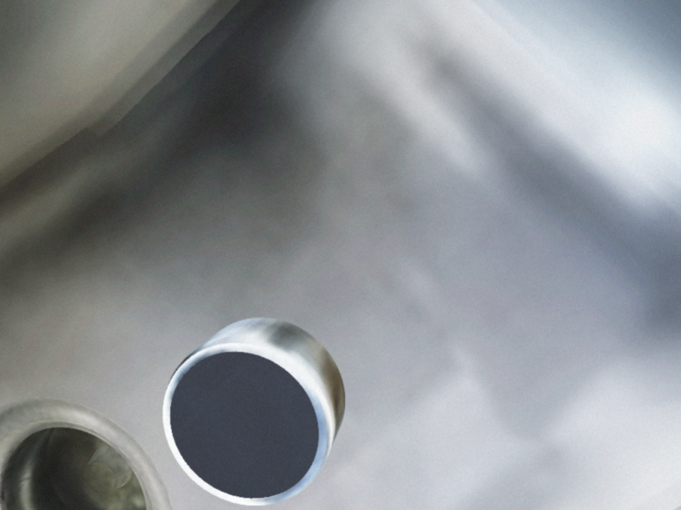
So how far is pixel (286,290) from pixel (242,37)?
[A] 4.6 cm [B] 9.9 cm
B
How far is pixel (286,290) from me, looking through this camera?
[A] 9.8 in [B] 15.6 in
A
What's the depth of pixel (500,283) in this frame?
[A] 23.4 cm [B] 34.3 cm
A
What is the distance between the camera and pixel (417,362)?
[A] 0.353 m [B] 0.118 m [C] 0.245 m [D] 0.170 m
C
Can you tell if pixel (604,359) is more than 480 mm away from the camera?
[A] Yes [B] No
B
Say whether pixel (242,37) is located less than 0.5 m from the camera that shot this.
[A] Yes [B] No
A
